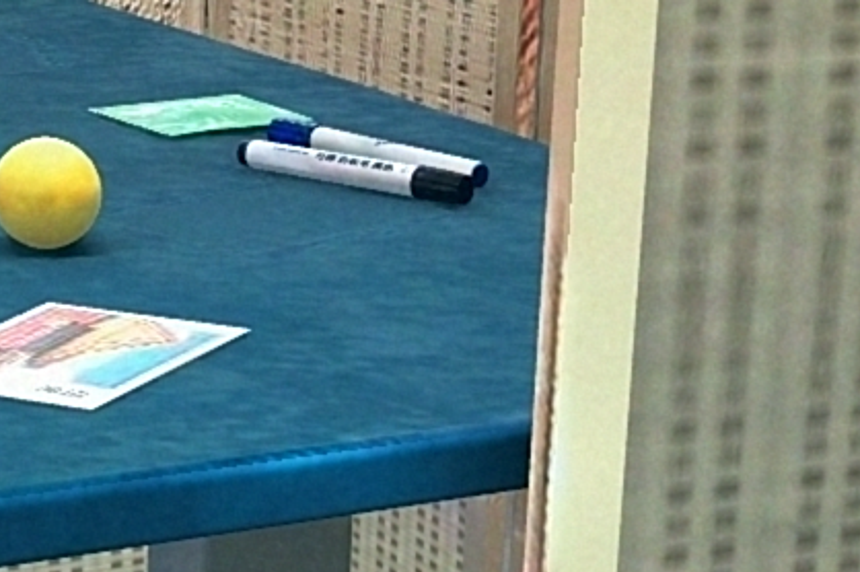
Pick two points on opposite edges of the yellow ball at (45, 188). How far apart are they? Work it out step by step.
Real size ≈ 5.0 cm
Opposite edges: (45, 138), (45, 248)
Size in pixels = 248 - 138 = 110 px
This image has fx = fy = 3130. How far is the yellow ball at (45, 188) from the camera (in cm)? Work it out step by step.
Distance = focal length * real size / size in pixels = 3130 * 5.0 / 110 = 142.3 cm
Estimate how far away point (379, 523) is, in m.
2.547
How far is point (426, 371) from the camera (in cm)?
127.7
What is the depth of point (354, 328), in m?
1.339
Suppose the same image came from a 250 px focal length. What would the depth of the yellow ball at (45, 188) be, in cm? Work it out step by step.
Distance = focal length * real size / size in pixels = 250 * 5.0 / 110 = 11.4 cm
